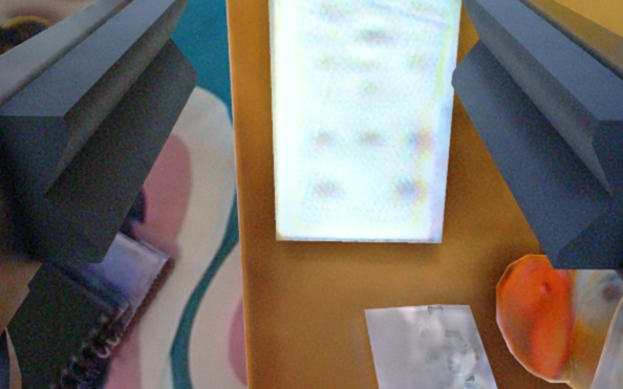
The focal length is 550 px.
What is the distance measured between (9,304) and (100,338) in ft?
1.131

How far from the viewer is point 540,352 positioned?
142 mm

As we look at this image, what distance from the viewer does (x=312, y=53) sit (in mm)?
129

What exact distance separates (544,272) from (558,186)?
0.080m

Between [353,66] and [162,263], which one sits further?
[162,263]

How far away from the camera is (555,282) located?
14.0 centimetres

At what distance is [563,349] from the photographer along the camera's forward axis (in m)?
0.140

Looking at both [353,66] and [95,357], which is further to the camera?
[95,357]

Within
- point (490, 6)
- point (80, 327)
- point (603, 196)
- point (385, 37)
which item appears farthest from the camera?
point (80, 327)

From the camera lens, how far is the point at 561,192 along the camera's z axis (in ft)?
0.225

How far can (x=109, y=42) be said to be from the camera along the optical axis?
0.077 meters

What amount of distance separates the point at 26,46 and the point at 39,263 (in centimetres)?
2.9

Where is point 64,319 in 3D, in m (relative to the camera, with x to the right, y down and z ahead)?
(-0.168, 0.085, 0.373)

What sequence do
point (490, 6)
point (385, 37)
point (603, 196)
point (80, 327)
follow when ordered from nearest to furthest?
point (603, 196)
point (490, 6)
point (385, 37)
point (80, 327)

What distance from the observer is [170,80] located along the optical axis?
0.103m

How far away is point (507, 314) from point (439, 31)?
0.075 m

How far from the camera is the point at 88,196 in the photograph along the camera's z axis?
6.7 centimetres

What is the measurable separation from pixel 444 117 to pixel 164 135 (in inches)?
2.69

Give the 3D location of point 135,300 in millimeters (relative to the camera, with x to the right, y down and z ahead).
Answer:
(-122, 74, 381)

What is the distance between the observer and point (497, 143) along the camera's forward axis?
8.7cm

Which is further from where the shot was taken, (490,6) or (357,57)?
(357,57)

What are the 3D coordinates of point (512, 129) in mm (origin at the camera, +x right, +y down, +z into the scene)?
(31, -10, 85)
